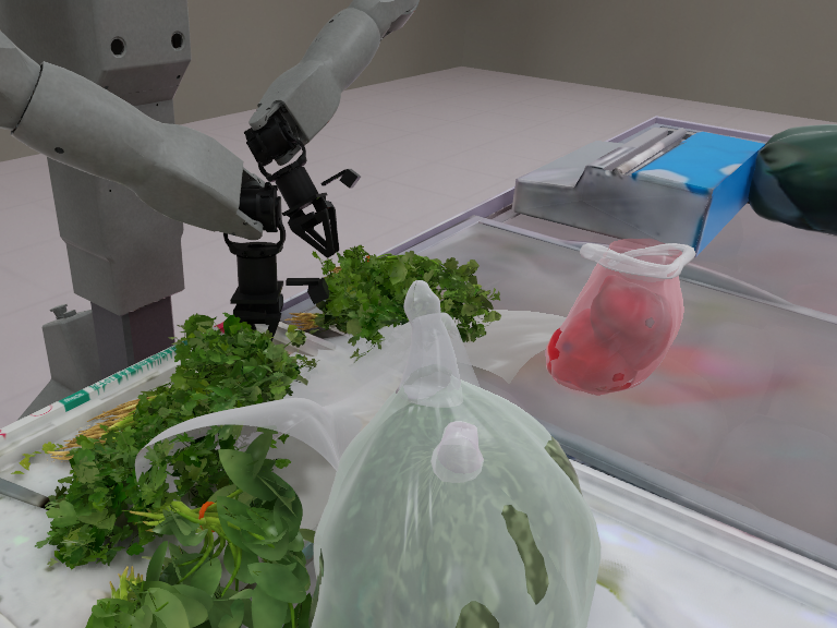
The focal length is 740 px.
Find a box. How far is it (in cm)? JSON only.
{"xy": [670, 194], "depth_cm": 160.3}
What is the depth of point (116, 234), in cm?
135.6
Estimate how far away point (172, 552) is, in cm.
69.6
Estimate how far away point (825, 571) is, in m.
0.756
